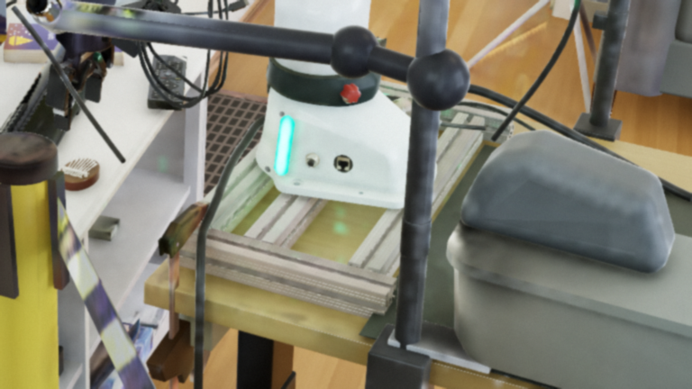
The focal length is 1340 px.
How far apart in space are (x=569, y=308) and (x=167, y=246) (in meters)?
0.437

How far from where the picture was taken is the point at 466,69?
1235 millimetres

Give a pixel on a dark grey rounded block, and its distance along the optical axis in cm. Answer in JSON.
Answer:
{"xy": [538, 185], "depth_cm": 129.7}

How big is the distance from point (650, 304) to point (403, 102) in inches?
21.10

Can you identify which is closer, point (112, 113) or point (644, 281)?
point (644, 281)

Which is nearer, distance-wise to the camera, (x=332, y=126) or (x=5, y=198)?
(x=5, y=198)

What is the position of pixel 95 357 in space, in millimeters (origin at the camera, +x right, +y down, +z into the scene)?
(-405, 264, 2176)

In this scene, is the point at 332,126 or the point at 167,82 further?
the point at 167,82

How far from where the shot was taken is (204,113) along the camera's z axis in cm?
241.5

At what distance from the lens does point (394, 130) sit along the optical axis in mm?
1591

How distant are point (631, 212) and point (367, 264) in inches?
13.31

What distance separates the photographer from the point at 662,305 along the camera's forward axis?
4.140 feet

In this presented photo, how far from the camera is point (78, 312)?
76.63 inches

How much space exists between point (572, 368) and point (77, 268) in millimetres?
517

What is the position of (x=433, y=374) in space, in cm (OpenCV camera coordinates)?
(9.2, 18.8, 140.3)

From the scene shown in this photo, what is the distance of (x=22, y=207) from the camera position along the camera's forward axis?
1.095 meters

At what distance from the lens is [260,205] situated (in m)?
1.651

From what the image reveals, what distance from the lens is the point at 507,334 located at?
1.329 meters
